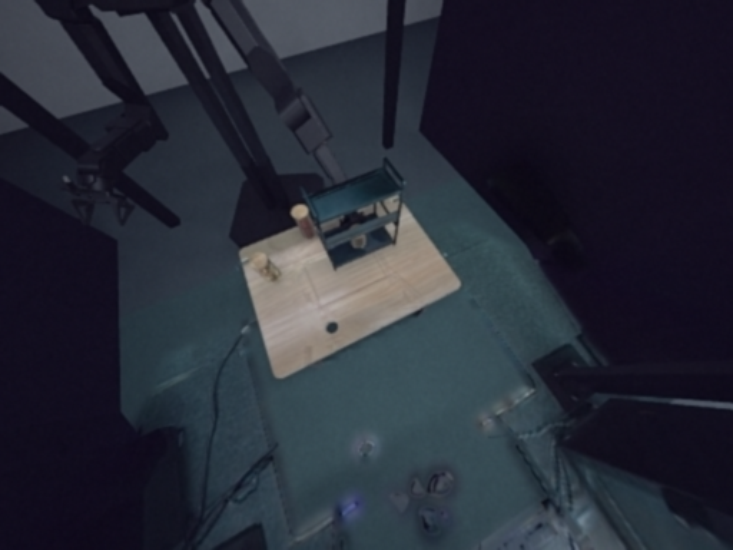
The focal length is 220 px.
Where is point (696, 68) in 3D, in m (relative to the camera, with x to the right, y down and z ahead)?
(1.099, -0.689, 0.742)

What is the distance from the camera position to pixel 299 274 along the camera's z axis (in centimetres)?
95.5

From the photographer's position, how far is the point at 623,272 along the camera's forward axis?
1087mm

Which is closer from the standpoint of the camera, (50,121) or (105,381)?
(50,121)

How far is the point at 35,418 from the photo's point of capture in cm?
95.9

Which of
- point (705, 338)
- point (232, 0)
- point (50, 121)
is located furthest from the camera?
point (50, 121)

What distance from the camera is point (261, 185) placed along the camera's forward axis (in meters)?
1.352

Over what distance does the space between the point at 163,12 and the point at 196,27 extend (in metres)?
0.103

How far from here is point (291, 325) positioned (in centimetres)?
86.5

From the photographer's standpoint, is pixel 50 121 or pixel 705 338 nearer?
pixel 705 338

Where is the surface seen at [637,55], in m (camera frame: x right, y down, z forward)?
(1.019, -0.826, 0.838)

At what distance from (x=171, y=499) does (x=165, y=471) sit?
0.119 meters

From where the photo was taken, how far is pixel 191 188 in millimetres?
1981

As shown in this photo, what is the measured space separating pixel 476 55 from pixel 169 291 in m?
2.564

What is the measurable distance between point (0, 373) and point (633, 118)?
281.3 cm

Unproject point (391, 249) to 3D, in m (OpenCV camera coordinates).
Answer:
(0.112, -0.112, 0.992)

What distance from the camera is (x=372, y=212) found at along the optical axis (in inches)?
41.71

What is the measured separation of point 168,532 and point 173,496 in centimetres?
12.2

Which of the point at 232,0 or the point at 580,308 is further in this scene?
the point at 580,308

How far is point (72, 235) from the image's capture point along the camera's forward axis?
1.440m

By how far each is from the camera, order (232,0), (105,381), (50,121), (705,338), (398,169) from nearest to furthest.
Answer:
1. (232,0)
2. (705,338)
3. (50,121)
4. (105,381)
5. (398,169)

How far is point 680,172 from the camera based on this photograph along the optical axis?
0.840m

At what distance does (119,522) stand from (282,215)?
1.609m
